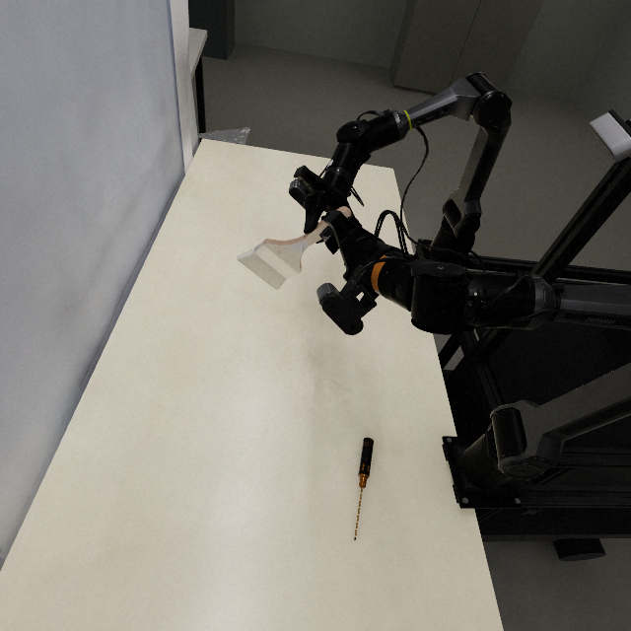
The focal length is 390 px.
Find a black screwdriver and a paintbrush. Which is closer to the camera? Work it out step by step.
Black screwdriver: pixel (362, 484), depth: about 64.0 cm
Paintbrush: pixel (267, 259), depth: about 72.7 cm
Comparison: 64.0 < 72.7
Answer: black screwdriver
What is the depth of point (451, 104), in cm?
71.5
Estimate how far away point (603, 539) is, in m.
1.404
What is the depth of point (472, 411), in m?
1.170
